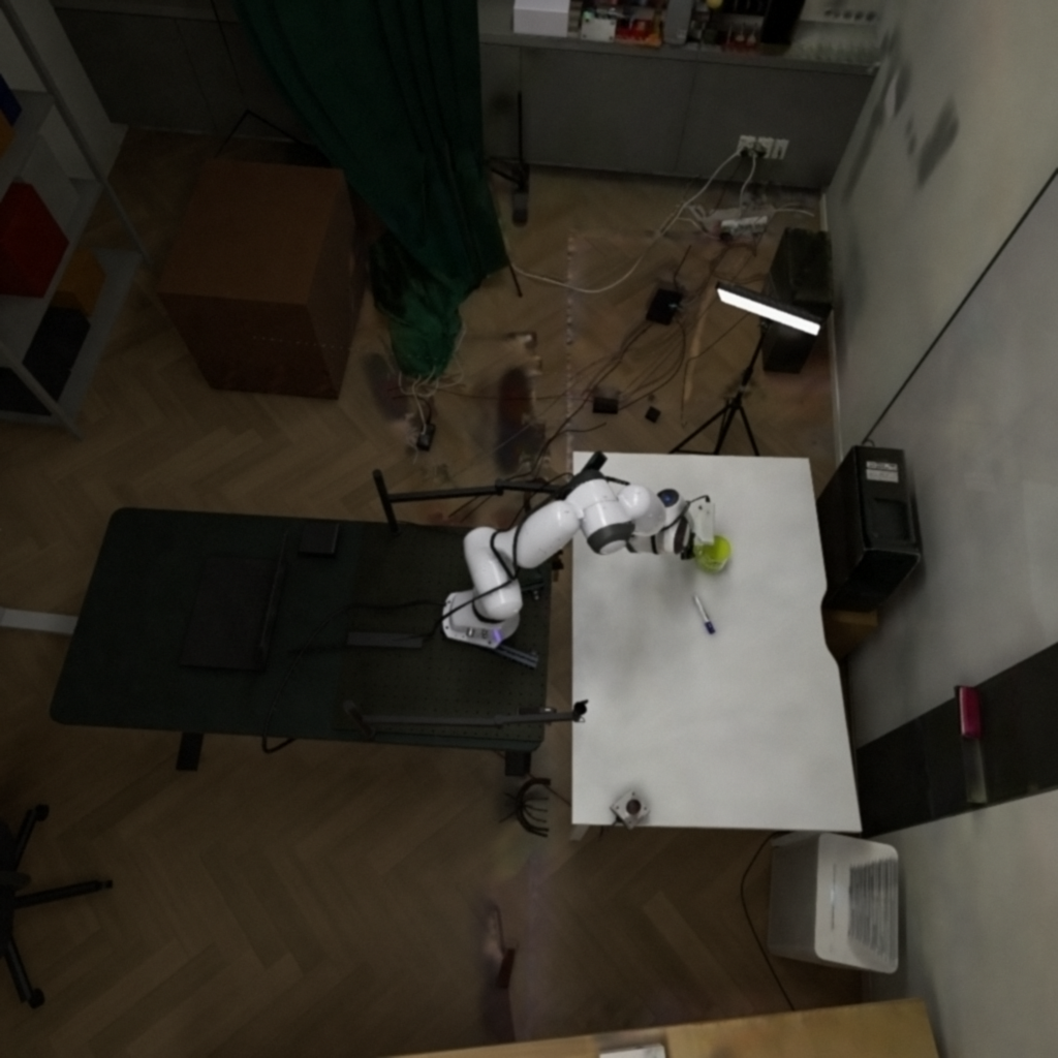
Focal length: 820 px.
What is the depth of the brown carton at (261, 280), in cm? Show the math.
Real size: about 96.8 cm
Opposite edges: (252, 392), (272, 164)
Apparent size = sqrt((272 - 252)^2 + (392 - 164)^2) = 229 px
Distance = focal length * real size / apparent size = 820 * 96.8 / 229 = 346.6 cm
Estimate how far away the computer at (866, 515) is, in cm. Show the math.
Real size: about 56.4 cm
Opposite edges: (863, 445), (872, 611)
Apparent size = sqrt((872 - 863)^2 + (611 - 445)^2) = 166 px
Distance = focal length * real size / apparent size = 820 * 56.4 / 166 = 278.6 cm
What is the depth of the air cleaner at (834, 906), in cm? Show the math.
Real size: about 39.2 cm
Opposite edges: (831, 967), (839, 835)
Apparent size = sqrt((839 - 831)^2 + (967 - 835)^2) = 132 px
Distance = focal length * real size / apparent size = 820 * 39.2 / 132 = 243.5 cm
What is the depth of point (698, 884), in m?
2.87
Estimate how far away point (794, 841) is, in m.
2.77
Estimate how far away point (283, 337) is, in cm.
336.0
